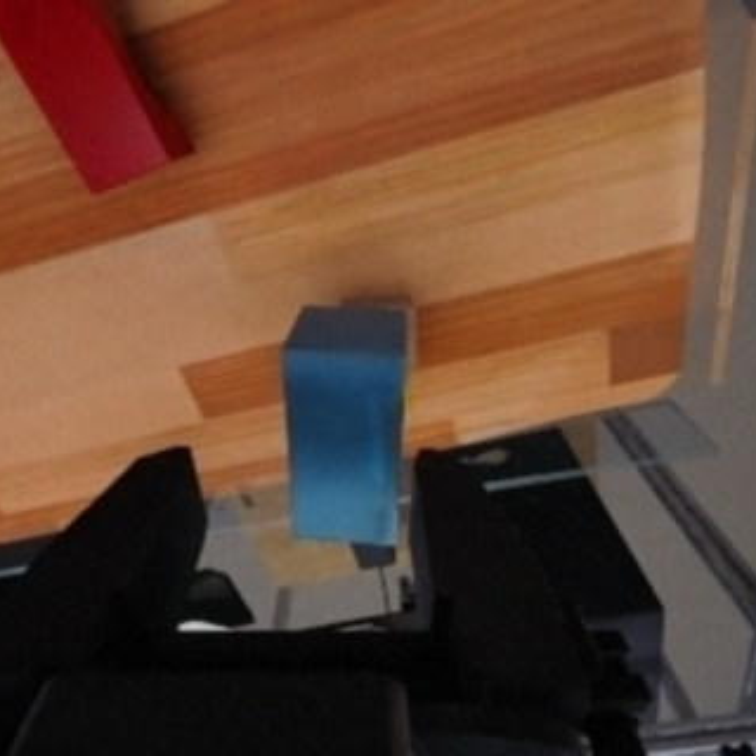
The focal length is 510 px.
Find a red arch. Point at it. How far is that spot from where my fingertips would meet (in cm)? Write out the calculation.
Where the fingertips would meet: pixel (306, 486), depth ≈ 11.1 cm
Red arch: pixel (100, 98), depth ≈ 15.1 cm
Forward = object depth − fingertip depth = 15.1 − 11.1 = 4.0 cm
Right of the fingertips ≈ -6.5 cm
Down from the fingertips ≈ -10.7 cm
Distance = √(forward² + right² + down²) = √(4.0² + (-6.5)² + (-10.7)²) = 13.1 cm
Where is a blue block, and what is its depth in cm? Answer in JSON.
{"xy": [341, 447], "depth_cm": 12.5}
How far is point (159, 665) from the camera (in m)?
0.07
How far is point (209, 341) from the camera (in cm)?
22.5
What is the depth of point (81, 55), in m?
0.15
